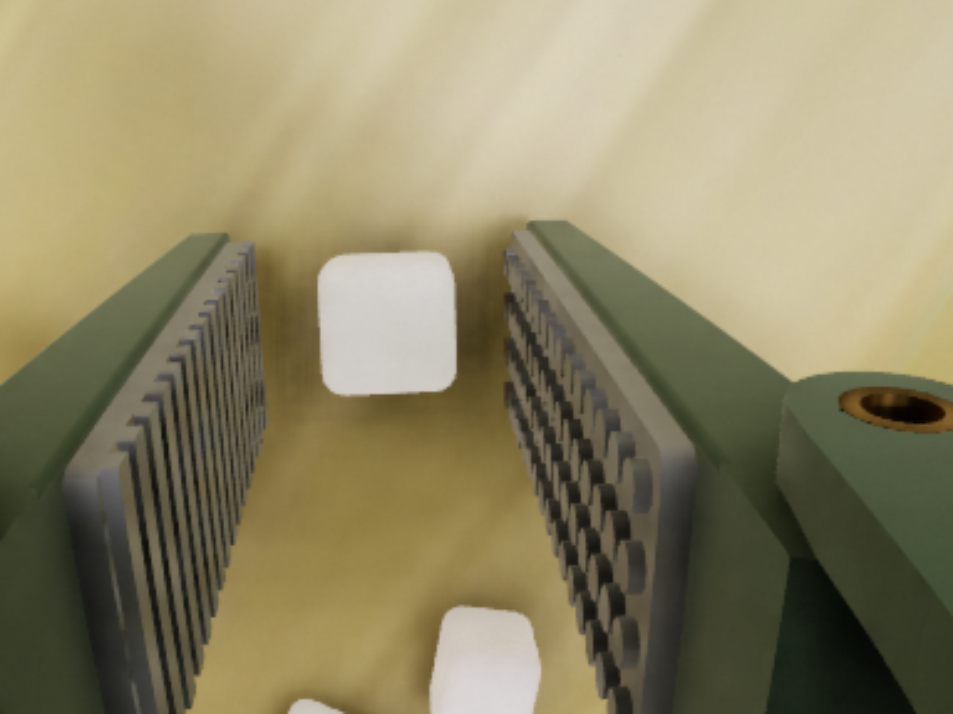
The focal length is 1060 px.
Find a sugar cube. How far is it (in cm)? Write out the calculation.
Pixel: (410, 326)
Edge pixels: (387, 252), (387, 394)
Apparent size = 394 - 252 = 142 px
Actual size ≈ 1.7 cm
Depth = focal length · actual size / apparent size = 1060 · 1.7 / 142 = 12.7 cm
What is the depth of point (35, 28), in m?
0.123
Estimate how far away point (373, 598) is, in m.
0.149
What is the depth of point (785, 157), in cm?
12.9
